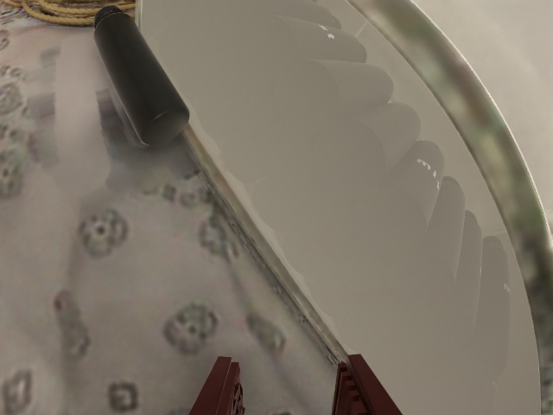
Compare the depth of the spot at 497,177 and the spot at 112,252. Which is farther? the spot at 112,252
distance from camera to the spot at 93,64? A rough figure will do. 4 inches
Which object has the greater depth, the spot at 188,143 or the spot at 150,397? the spot at 188,143
